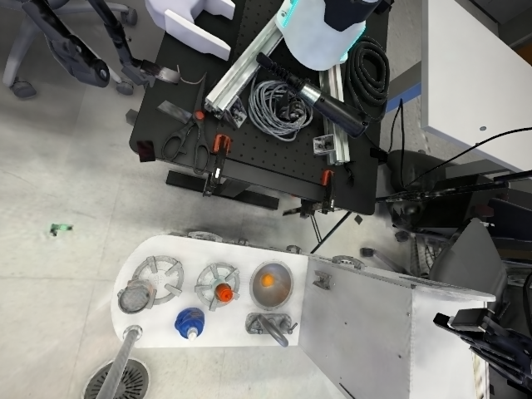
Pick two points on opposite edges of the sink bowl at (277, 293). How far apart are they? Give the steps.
Actual size ≈ 16.4 cm
Edge pixels: (271, 260), (271, 310)
Size in the image = 310 − 260 = 50 px
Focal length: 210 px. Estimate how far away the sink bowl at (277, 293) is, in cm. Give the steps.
Depth = focal length × actual size / size in the image = 210 × 16.4 / 50 = 68.9 cm
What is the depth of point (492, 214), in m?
1.236
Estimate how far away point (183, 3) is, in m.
0.403
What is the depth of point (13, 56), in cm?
77.4
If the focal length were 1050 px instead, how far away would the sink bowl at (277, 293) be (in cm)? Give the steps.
Depth = focal length × actual size / size in the image = 1050 × 16.4 / 50 = 344.4 cm
